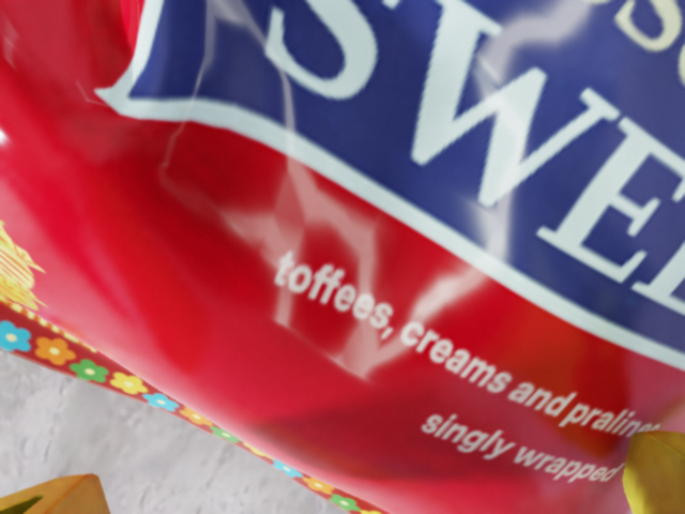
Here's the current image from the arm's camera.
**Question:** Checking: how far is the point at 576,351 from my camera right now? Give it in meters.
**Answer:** 0.083 meters

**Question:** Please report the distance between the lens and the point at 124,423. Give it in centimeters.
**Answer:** 16.2 centimeters

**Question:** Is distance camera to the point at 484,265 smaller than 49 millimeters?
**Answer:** no

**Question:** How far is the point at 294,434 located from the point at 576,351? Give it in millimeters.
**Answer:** 46 millimeters

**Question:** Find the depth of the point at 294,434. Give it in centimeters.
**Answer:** 9.0 centimeters

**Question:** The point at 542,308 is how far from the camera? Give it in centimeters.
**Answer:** 7.9 centimeters

